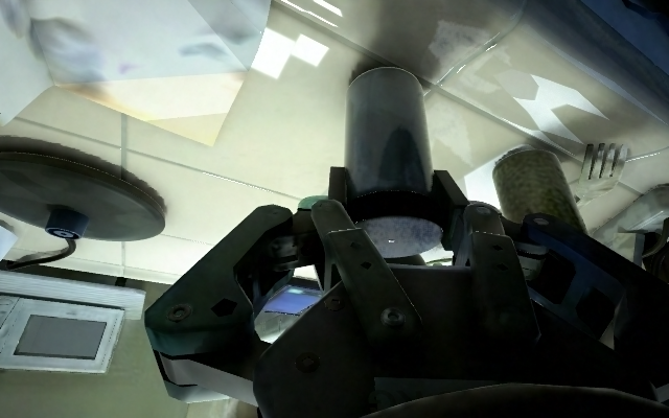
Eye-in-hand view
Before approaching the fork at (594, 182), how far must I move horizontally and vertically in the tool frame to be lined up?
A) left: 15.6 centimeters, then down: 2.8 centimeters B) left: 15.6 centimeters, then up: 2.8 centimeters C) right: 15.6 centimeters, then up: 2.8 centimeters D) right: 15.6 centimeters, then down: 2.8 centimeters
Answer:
D)
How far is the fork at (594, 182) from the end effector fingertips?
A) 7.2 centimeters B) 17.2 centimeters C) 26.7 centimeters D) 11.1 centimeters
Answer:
B)
